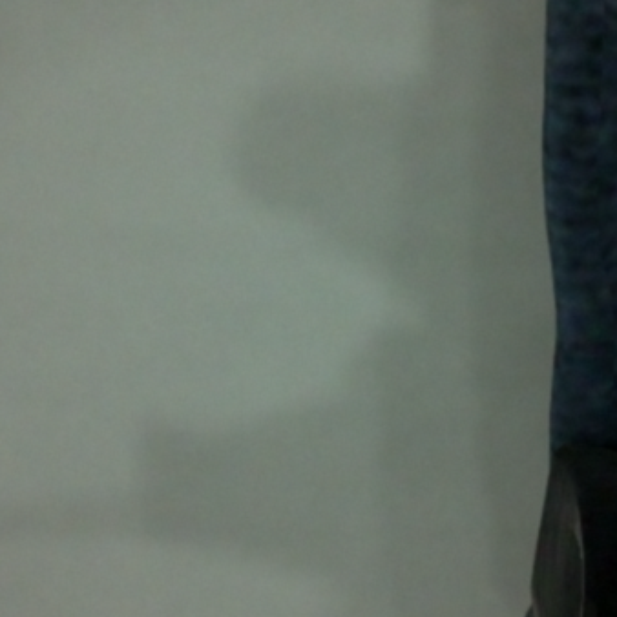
Depth of point <530, 145> minus depth of point <614, 210>? (Unit: inches) Answer: Roughly 4.5 inches
Distance of point <504, 351> relative to point <490, 30>? (Unit: inches) Answer: Roughly 2.6 inches
What is the direct line distance between point <614, 210> and point <210, 48>? (Unit: inches) Answer: Roughly 5.0 inches
What's the camera depth reading for point <490, 179>? (Unit: inches) Answer: Roughly 9.3 inches
So is point <504, 351> further from the camera than 4 inches, would you say? Return a boolean. Answer: True
